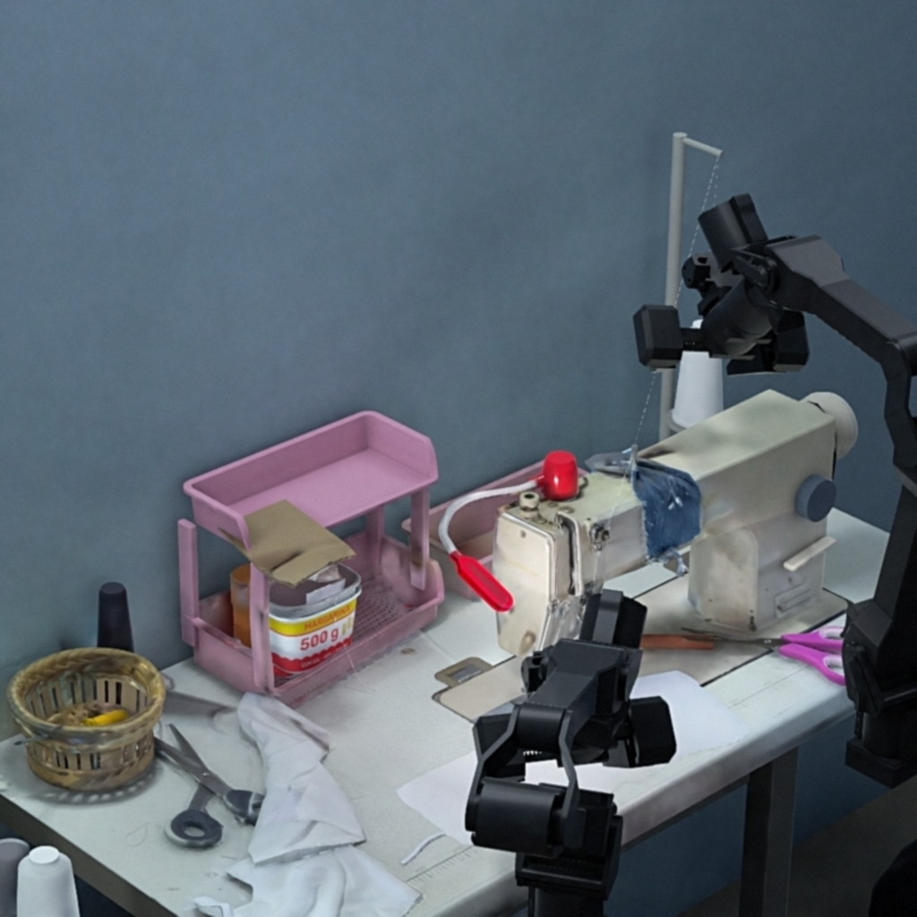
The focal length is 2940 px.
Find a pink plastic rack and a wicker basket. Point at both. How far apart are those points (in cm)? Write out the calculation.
Pink plastic rack: pixel (340, 458), depth ≈ 316.6 cm
Wicker basket: pixel (128, 759), depth ≈ 290.4 cm
Difference across the image ≈ 35.8 cm
Depth difference = 316.6 - 290.4 = 26.2 cm
Distance = √(difference across the image² + depth difference²) = √(35.8² + 26.2²) = 44.4 cm
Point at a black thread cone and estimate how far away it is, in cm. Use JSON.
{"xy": [111, 622], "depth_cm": 298.1}
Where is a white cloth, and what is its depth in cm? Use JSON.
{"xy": [295, 790], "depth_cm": 285.0}
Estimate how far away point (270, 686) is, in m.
3.011
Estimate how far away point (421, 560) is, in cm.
318.6
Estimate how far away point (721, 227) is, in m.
2.953
